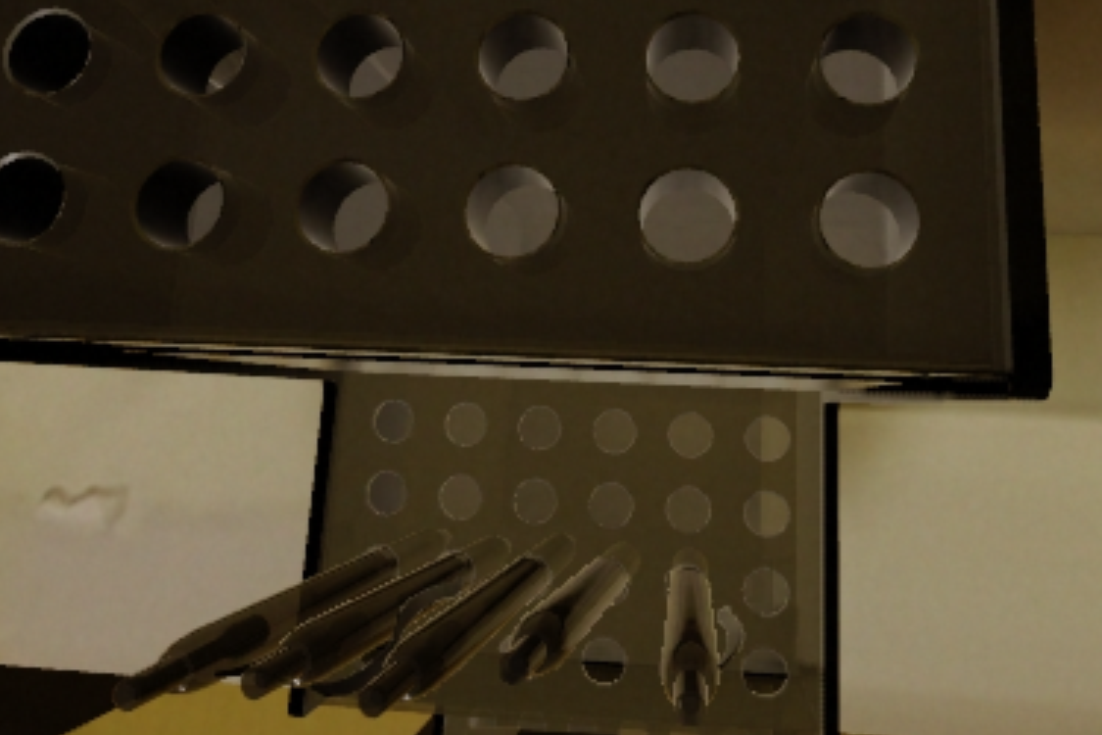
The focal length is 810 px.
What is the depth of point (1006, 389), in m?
0.086
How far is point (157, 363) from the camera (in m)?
0.147
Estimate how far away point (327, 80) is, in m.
0.102
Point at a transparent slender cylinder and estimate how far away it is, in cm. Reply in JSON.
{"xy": [480, 612], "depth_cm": 16.3}
